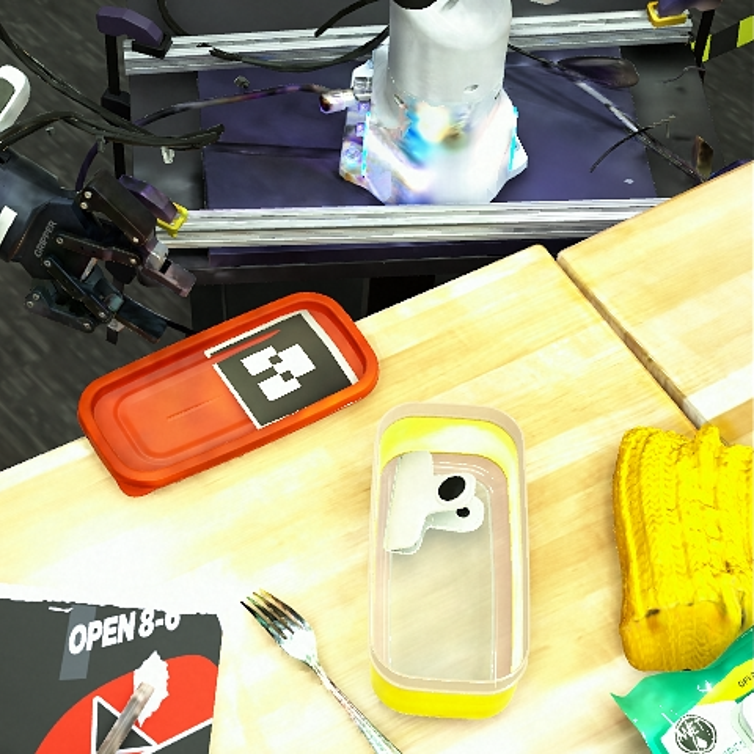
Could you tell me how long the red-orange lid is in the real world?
Approximately 0.24 m.
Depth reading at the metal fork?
Close to 1.34 m.
